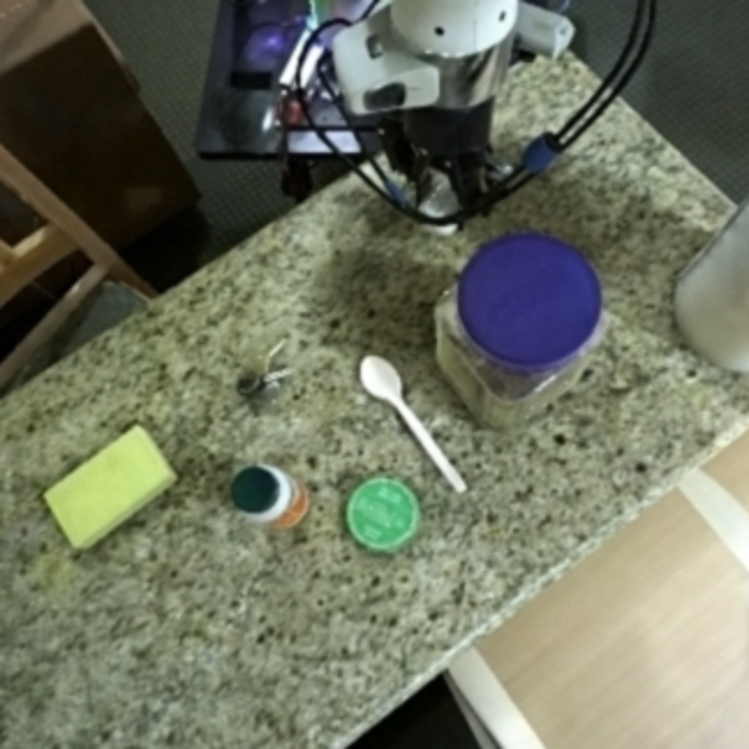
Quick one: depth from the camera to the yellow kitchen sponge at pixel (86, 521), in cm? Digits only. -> 60.1
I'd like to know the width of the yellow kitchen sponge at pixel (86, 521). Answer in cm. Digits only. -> 7.2
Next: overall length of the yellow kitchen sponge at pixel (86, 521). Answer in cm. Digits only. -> 11.9
